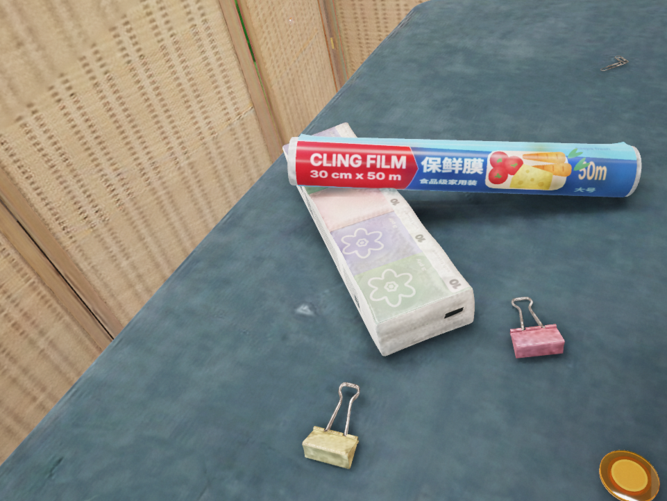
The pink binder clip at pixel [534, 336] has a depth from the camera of 37 cm.
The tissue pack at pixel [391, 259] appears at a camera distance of 41 cm.
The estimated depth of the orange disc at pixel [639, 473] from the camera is 30 cm.
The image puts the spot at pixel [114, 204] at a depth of 96 cm.
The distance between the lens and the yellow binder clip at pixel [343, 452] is 34 cm.
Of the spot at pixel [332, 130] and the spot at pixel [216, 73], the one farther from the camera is the spot at pixel [216, 73].
